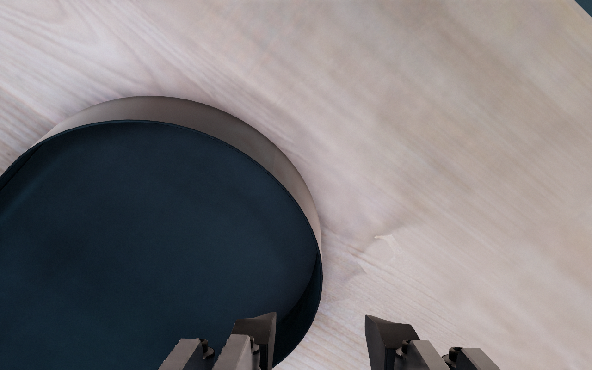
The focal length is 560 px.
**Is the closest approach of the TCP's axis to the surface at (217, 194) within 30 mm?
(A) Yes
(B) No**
B

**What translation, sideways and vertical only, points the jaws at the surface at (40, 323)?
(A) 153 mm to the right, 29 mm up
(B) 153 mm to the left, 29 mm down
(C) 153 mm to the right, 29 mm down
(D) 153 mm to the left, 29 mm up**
B

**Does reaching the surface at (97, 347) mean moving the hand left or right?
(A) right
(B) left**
B

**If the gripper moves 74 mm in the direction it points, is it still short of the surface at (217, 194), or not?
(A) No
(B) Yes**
A

